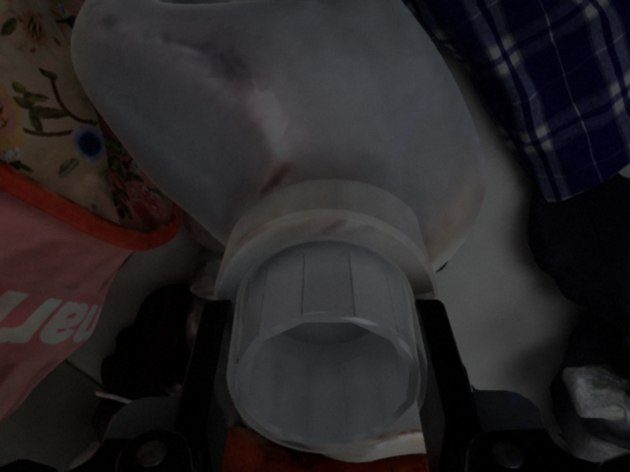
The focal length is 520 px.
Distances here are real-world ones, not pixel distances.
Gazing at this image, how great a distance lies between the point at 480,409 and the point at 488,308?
0.433m

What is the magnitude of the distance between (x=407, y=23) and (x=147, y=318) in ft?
1.185

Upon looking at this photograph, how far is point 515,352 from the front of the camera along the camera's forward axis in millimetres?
535

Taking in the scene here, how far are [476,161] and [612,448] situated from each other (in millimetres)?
432

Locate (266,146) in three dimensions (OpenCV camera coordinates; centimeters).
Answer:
(-1.3, -2.4, 13.7)

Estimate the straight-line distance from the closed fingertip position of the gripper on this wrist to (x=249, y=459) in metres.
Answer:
0.290

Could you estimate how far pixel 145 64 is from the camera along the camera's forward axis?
0.459ft

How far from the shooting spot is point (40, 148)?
226 mm

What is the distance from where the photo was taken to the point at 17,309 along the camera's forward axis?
0.266 m

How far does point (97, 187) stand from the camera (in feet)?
0.818

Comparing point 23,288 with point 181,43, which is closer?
point 181,43

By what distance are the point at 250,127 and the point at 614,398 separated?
43.5 centimetres

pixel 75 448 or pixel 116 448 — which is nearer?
pixel 116 448

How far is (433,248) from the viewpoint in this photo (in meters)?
0.168

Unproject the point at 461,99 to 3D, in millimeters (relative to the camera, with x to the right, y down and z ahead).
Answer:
(52, -48, 182)

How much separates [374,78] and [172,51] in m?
0.057

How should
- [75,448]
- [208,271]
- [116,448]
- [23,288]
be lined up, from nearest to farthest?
[116,448] → [23,288] → [208,271] → [75,448]

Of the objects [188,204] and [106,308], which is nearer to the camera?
[188,204]

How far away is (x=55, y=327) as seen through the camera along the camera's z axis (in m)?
0.293

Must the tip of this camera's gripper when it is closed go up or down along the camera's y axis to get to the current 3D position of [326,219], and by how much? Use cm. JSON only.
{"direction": "up", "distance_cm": 2.6}

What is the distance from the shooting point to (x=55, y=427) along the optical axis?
48.6 centimetres

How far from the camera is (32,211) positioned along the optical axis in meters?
0.226

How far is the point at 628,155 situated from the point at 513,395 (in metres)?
0.353

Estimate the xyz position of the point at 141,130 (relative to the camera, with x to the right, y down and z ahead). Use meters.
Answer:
(-0.050, -0.030, 0.147)

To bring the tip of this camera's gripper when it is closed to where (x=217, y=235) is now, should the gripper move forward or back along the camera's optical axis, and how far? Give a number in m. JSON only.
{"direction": "forward", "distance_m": 0.033}

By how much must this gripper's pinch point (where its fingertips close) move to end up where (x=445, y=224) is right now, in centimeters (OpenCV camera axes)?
(4.0, -2.6, 3.6)

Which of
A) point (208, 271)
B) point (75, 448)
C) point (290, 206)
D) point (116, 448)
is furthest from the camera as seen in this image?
point (75, 448)
